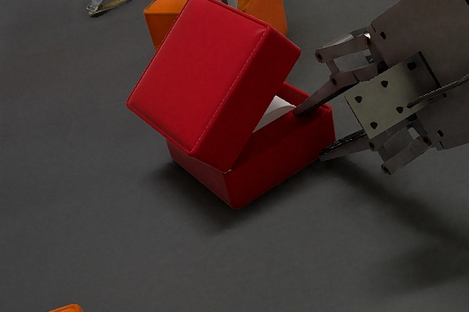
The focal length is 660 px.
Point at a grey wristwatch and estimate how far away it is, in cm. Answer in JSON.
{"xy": [94, 9], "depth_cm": 79.6}
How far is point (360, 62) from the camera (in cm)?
42.5
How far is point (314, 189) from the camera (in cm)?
48.9
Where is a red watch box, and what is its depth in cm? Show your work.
Location: (214, 45)
Opposite edges: (162, 42), (308, 163)
Apparent size = √((308 - 162)² + (163 - 42)²) = 190 px
Actual size ≈ 14.2 cm
Depth = focal length · actual size / apparent size = 660 · 14.2 / 190 = 49.3 cm
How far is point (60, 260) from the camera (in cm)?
47.3
